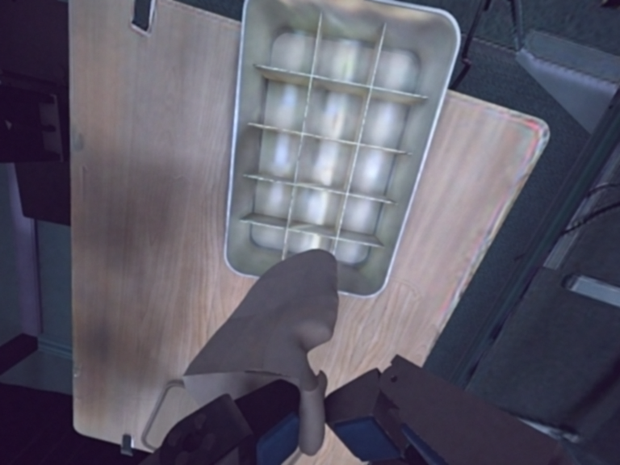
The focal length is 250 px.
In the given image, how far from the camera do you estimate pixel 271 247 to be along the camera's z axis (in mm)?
377

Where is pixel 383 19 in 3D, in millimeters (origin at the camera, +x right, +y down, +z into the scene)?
(71, -205, 245)

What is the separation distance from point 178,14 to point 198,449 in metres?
0.409

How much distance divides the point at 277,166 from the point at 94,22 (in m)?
0.273

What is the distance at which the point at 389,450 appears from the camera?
10.0 cm

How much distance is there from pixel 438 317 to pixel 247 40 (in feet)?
1.457

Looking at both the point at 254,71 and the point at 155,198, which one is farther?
the point at 155,198

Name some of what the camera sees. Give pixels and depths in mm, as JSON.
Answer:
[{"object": "table clamp", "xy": [140, 13], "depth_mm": 298}]

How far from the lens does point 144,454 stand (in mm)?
1246

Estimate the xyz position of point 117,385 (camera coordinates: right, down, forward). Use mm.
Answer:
(-370, 294, 489)

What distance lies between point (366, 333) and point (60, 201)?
2.749ft

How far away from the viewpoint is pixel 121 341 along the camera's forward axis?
1.492 ft

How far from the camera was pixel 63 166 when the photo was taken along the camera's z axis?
0.647m

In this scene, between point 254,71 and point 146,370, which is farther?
point 146,370

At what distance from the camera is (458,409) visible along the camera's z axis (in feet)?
0.262

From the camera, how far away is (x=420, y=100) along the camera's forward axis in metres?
0.280

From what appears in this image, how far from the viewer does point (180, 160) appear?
1.150 ft

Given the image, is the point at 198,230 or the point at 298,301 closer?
the point at 298,301
